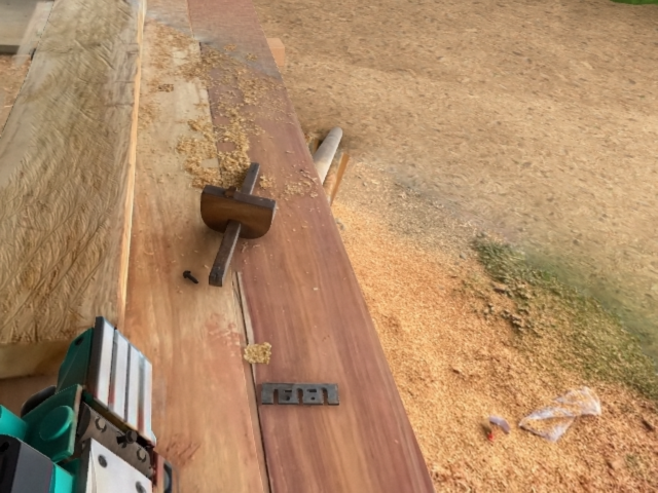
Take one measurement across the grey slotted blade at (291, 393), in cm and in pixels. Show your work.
True span ~ 8.1 cm
Endpoints: (262, 393), (338, 394)
Apparent span = sqrt((338 - 262)**2 + (394 - 393)**2) = 76 px
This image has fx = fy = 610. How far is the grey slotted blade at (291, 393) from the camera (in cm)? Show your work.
Depth = focal length * true span / apparent span = 610 * 8.1 / 76 = 65.0 cm
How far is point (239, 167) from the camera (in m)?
0.973
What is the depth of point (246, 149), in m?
1.019
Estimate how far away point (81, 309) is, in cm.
63.8
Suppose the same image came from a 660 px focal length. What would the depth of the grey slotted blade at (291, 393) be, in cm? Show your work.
Depth = focal length * true span / apparent span = 660 * 8.1 / 76 = 70.3 cm
